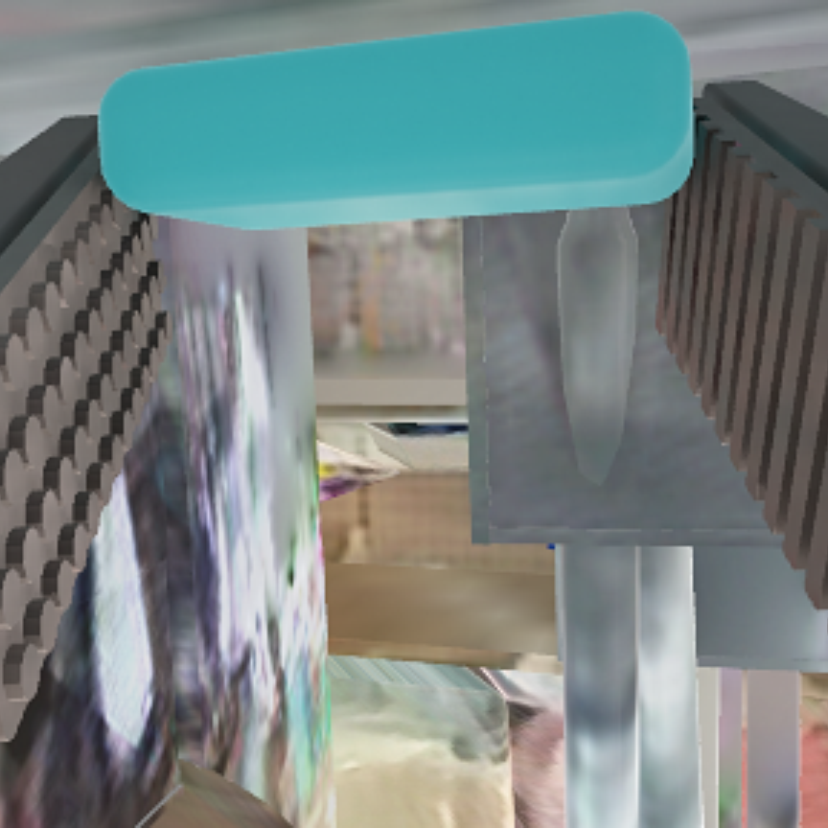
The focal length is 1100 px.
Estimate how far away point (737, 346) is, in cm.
8.2
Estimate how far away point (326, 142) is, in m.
0.077
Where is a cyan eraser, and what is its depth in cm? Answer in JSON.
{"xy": [516, 145], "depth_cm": 7.3}
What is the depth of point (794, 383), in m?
0.070
